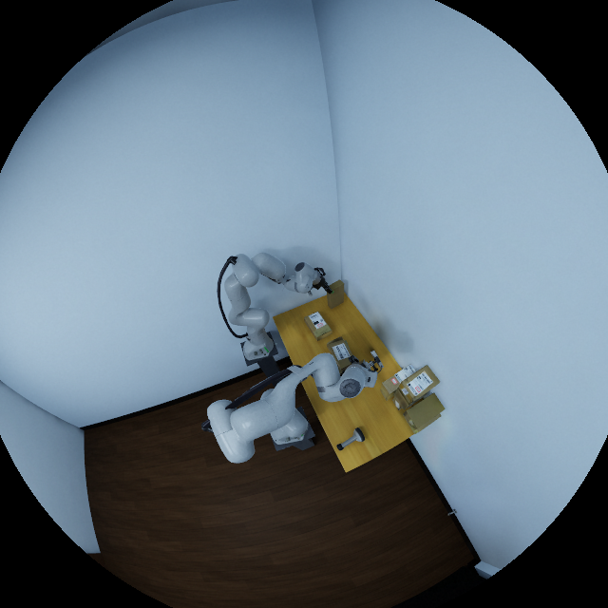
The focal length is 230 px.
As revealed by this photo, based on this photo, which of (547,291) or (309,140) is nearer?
(547,291)

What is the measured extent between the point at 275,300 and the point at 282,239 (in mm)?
487

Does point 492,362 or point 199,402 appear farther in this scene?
point 199,402

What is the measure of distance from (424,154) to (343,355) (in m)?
1.109

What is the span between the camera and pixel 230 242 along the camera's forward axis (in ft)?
3.922

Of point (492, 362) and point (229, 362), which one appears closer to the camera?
point (492, 362)

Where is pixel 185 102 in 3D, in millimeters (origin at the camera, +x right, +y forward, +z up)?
(-505, 605, 862)

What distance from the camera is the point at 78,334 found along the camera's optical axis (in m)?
1.059

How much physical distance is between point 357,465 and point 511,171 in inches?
53.63

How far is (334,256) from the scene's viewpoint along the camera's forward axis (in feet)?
5.167

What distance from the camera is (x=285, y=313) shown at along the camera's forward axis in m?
1.732

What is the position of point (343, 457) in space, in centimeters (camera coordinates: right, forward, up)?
(21.1, 101.9, -82.2)

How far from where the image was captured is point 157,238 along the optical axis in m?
0.988

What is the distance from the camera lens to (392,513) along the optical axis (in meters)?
1.181

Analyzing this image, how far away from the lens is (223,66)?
1.784 feet

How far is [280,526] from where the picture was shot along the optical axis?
122.4 cm

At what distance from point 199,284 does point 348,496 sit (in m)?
1.950
